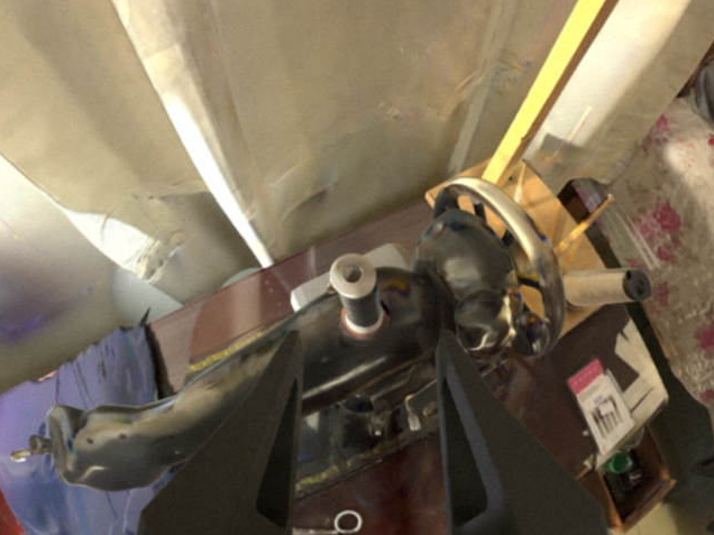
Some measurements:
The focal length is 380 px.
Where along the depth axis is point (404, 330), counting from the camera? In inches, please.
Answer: approximately 8.3 in
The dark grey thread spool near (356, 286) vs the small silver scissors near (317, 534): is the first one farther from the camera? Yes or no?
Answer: no
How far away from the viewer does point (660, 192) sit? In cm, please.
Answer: approximately 65.0 cm
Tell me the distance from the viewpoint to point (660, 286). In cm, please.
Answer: approximately 73.2 cm
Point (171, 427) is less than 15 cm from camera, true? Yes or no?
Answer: no
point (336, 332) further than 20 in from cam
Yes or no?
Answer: no
